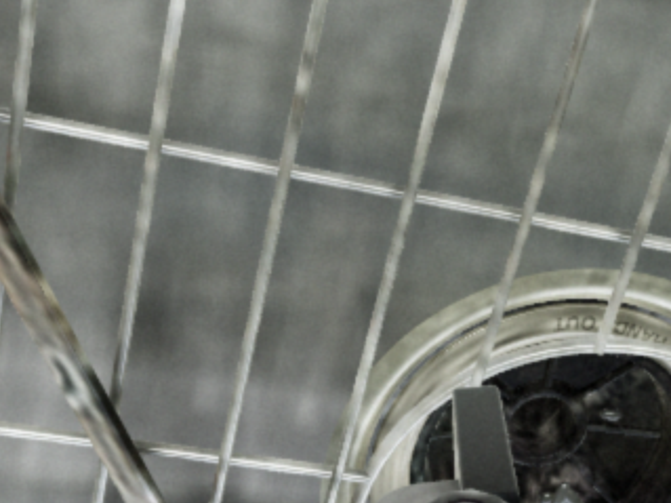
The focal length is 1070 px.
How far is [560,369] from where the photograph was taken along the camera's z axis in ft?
1.067

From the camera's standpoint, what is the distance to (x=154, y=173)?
22.6 centimetres

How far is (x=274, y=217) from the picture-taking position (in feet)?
0.756

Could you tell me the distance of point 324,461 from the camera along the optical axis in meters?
0.297

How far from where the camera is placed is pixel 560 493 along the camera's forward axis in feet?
1.046

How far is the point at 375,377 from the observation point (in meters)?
0.287

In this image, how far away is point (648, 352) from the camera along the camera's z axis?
0.821 feet

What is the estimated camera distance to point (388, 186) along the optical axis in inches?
9.10
